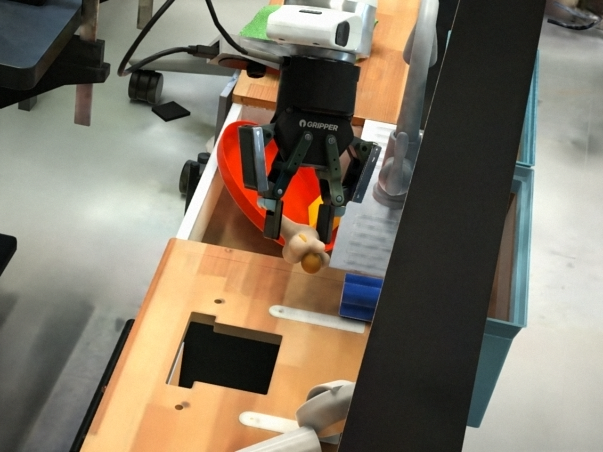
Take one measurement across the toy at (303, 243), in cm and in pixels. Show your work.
True span: about 4.0 cm
Edges: (292, 263), (312, 227)
Span in pixels = sqrt((312 - 292)^2 + (263 - 227)^2) = 41 px
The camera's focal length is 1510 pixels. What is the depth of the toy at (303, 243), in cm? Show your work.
Depth = focal length * true span / span in pixels = 1510 * 4.0 / 41 = 147.3 cm
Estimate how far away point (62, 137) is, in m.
2.802
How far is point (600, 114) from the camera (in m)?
3.180
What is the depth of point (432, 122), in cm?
101.9
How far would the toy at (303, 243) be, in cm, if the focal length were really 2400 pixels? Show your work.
Depth = focal length * true span / span in pixels = 2400 * 4.0 / 41 = 234.1 cm
